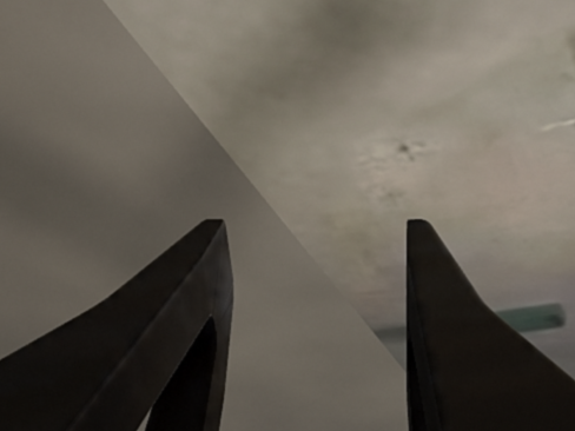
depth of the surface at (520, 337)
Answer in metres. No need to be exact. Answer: The camera is 0.10 m from the surface at (520, 337).
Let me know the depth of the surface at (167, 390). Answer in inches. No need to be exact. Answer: About 5 in.
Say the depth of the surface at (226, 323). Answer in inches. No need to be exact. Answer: Maybe 6 in.
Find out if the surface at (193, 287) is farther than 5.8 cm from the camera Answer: Yes
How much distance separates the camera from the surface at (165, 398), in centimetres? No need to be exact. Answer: 13 cm.
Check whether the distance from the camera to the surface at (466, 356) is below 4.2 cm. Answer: No
